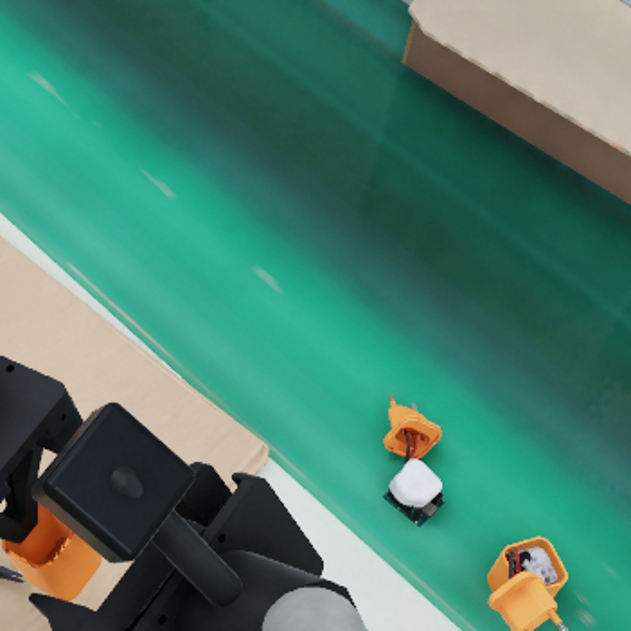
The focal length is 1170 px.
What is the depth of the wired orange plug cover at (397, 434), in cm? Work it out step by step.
Actual size: about 3.1 cm
Opposite edges: (386, 448), (417, 413)
Size in pixels = sqrt((417 - 386)^2 + (448 - 413)^2) = 47 px
Depth = focal length * actual size / size in pixels = 1170 * 3.1 / 47 = 77.2 cm
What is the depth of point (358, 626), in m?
0.407
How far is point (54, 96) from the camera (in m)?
0.904
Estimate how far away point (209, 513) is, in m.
0.490
